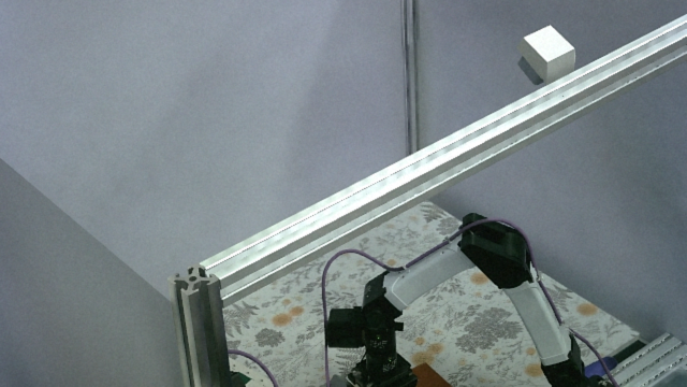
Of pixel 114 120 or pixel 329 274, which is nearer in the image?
pixel 114 120

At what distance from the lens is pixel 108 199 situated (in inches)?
111.88

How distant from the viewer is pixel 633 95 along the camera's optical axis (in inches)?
107.25

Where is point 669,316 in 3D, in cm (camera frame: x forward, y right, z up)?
(290.0, 64.4, -24.3)

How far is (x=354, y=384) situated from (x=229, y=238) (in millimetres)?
524

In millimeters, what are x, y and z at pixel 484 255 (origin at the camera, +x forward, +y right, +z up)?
(2483, 239, -104)

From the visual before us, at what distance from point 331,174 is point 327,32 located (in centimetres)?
34.7

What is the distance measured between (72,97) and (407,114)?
881mm

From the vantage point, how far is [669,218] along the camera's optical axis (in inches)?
109.63

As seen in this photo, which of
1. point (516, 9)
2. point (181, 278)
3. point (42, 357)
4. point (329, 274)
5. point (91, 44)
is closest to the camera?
point (181, 278)

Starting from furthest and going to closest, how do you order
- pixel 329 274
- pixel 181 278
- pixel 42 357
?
pixel 329 274 > pixel 42 357 > pixel 181 278

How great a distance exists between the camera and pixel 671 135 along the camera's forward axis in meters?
2.689

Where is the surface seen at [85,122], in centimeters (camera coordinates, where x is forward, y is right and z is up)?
(272.5, -47.9, 13.3)

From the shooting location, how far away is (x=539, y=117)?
1764mm

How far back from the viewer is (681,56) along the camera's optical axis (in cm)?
190.5

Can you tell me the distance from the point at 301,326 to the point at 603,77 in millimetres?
1318

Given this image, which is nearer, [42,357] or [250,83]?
[42,357]

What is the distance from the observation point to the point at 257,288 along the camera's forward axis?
61.79 inches

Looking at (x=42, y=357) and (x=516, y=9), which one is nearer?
(x=42, y=357)

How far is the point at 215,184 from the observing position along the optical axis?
3.008 metres

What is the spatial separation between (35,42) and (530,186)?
1091 mm

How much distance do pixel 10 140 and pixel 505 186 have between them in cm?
108.3

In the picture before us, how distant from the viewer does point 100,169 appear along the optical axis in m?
2.796
